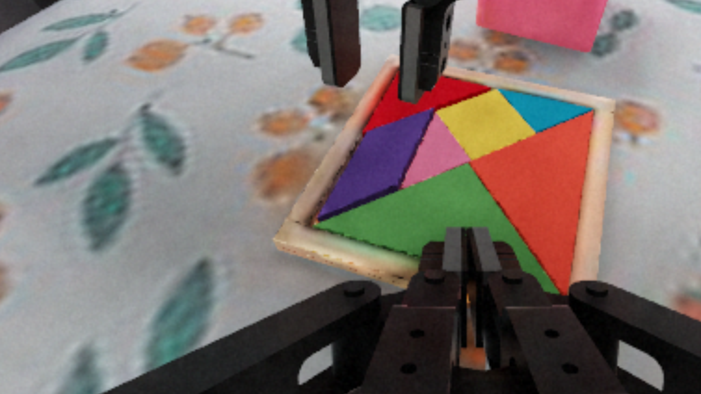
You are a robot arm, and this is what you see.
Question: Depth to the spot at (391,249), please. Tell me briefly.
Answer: About 6 inches from the camera.

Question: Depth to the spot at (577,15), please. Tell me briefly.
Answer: About 8 inches from the camera.

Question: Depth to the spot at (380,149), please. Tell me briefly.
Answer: About 7 inches from the camera.

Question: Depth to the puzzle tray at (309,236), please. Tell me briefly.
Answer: About 7 inches from the camera.

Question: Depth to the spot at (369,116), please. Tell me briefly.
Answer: About 8 inches from the camera.

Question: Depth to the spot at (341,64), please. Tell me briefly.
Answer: About 7 inches from the camera.

